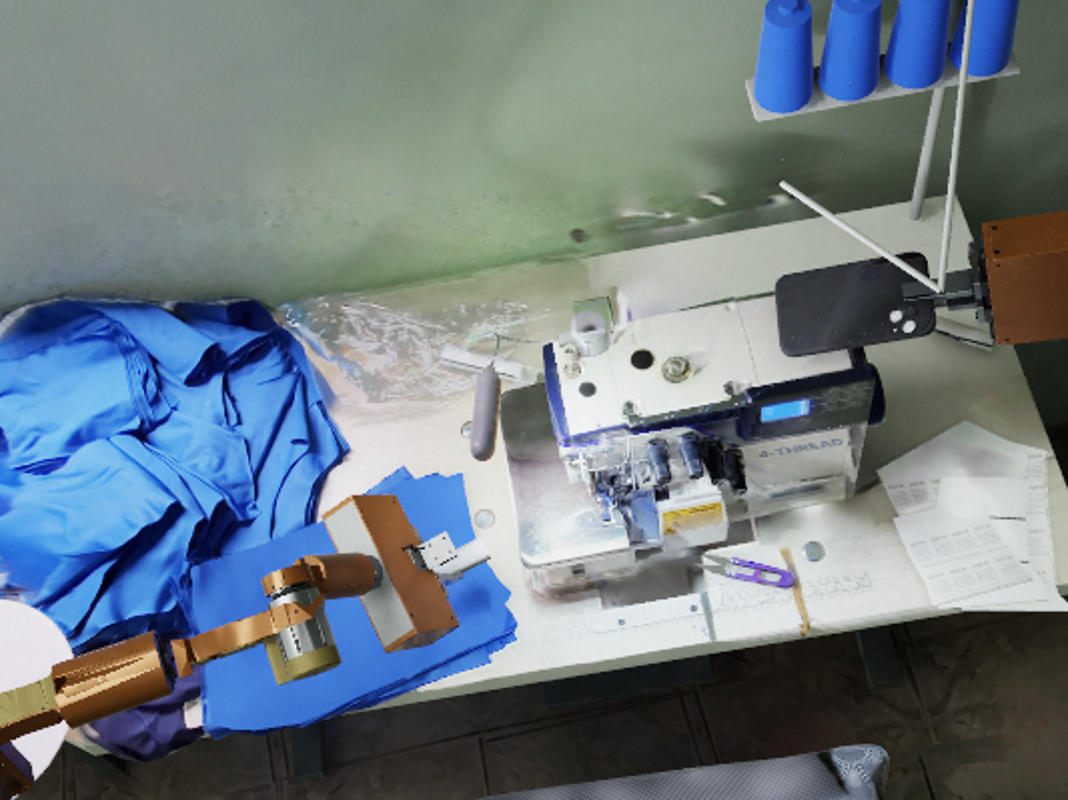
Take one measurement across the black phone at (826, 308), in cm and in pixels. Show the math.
Real size ≈ 12.4 cm
Endpoints: (777, 317), (903, 296)
Size in the image = √((903 − 777)² + (317 − 296)²) = 128 px
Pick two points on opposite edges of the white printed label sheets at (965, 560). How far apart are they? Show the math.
Real size ≈ 10.9 cm
Endpoints: (951, 503), (975, 595)
Size in the image = √((975 − 951)² + (595 − 503)²) = 95 px
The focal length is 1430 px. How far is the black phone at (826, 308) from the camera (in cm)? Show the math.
Depth = focal length × real size ÷ size in the image = 1430 × 12.4 ÷ 128 = 138.5 cm
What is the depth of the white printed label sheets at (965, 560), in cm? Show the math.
Depth = focal length × real size ÷ size in the image = 1430 × 10.9 ÷ 95 = 164.1 cm
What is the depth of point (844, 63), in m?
1.474
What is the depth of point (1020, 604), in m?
1.560
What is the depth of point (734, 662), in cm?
237.6
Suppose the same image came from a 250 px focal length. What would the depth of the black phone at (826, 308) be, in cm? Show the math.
Depth = focal length × real size ÷ size in the image = 250 × 12.4 ÷ 128 = 24.2 cm
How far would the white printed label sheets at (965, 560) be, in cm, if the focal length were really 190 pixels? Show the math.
Depth = focal length × real size ÷ size in the image = 190 × 10.9 ÷ 95 = 21.8 cm
